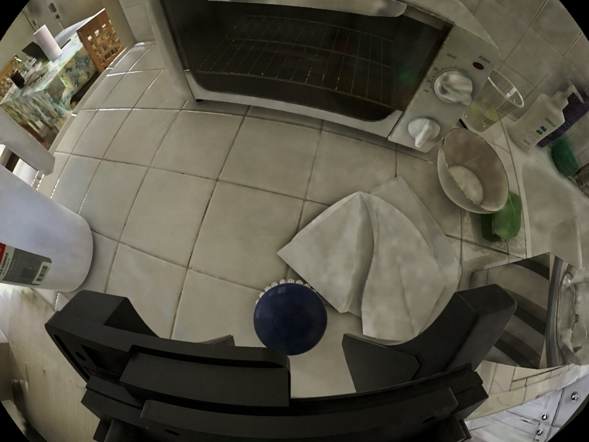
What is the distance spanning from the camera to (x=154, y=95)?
33.3cm

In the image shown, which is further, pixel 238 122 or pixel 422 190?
pixel 238 122

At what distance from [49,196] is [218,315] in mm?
399

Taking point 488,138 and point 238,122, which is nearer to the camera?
point 238,122

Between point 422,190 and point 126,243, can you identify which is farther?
point 422,190

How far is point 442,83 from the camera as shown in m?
0.172

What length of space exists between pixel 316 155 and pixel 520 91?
51.7 centimetres

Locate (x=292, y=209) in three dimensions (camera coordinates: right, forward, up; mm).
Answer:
(-2, 275, 14)

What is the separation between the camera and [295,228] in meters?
0.268

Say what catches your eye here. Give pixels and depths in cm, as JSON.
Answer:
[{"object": "dish brush", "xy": [304, 323], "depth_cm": 16.2}, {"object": "soap dispenser bottle", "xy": [524, 131], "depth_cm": 30.8}, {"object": "beige bowl", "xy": [458, 174], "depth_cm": 28.6}, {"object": "white cloth", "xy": [396, 274], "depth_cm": 24.2}, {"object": "dining chair", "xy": [95, 40], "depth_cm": 65.3}, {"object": "green sponge", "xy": [555, 152], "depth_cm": 33.0}]

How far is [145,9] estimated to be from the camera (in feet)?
1.037

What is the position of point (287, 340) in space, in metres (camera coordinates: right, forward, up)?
(-0.005, 0.159, -0.088)

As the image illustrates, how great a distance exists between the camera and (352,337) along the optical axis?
126 mm

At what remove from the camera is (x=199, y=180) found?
0.282m

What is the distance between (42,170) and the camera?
182mm

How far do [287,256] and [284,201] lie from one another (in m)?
0.067

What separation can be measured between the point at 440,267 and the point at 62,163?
2.130 feet

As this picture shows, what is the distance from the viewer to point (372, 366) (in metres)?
0.095
